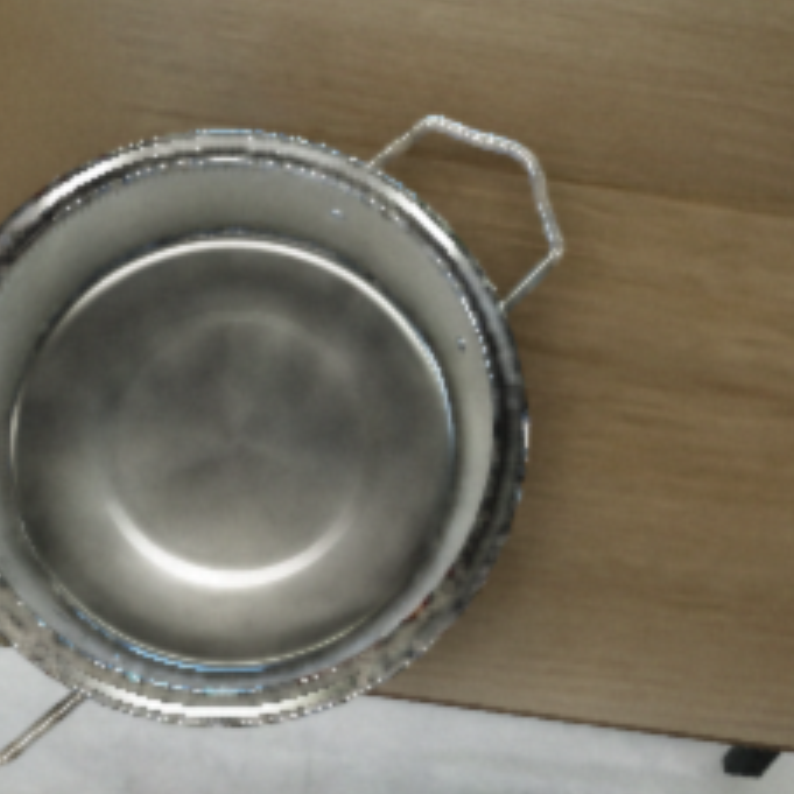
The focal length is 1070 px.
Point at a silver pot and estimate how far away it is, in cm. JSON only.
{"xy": [306, 442], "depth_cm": 20.5}
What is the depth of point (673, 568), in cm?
20.7
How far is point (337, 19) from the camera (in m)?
0.221
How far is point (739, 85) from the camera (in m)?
0.225
